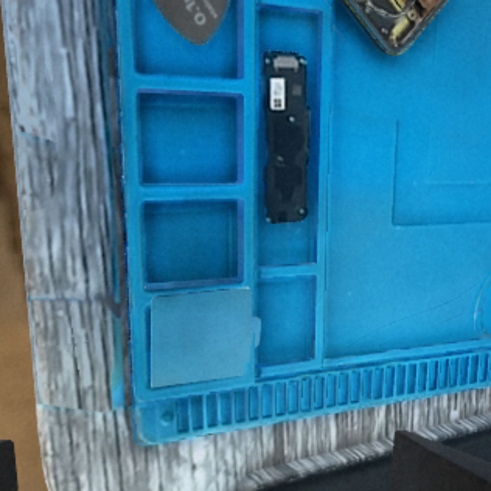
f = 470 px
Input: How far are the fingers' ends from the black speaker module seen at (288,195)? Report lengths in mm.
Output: About 119 mm.
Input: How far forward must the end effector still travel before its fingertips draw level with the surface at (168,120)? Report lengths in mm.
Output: That'd be 92 mm.
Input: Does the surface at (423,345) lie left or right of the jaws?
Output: Right, no doubt.
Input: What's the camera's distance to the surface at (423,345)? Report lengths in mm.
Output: I'd estimate 241 mm.
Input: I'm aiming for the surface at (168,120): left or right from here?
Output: Left, judging by the image.
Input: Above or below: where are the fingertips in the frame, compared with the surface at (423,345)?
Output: The fingertips appear below the surface at (423,345) in the frame.
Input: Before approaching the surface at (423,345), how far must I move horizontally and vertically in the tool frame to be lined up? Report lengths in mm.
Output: Move 99 mm right and 23 mm down.
